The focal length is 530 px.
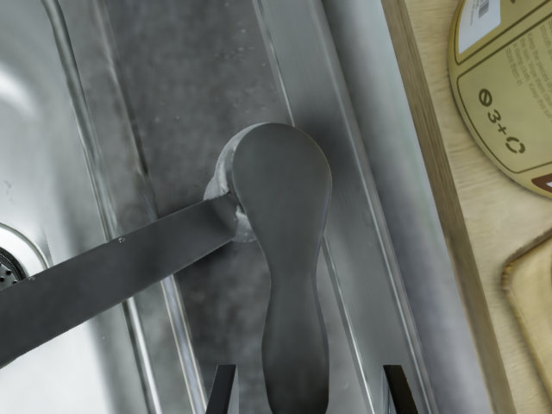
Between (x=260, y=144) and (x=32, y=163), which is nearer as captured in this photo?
(x=260, y=144)

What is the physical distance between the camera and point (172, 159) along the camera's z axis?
0.301 m

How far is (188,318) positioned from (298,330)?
0.122 m

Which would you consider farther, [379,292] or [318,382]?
[379,292]

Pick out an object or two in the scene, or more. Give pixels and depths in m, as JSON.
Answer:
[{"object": "tap lever", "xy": [285, 234], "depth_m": 0.192}, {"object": "faucet", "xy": [60, 297], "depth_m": 0.205}]

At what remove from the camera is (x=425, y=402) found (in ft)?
0.800

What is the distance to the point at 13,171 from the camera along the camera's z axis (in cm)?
41.9

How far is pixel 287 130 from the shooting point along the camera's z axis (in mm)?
211

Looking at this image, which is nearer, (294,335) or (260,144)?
(294,335)

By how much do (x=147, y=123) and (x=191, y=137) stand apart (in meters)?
0.025

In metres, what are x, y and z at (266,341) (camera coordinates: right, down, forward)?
(-0.003, 0.046, 0.180)

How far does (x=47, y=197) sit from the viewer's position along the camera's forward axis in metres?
0.419

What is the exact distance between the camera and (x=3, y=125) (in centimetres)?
42.2

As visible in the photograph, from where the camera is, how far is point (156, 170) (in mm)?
298

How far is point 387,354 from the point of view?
27.0 cm

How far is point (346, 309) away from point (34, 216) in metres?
0.259

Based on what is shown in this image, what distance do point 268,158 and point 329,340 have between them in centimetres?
14.5

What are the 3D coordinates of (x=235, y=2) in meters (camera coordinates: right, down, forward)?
(-0.025, -0.127, 0.327)
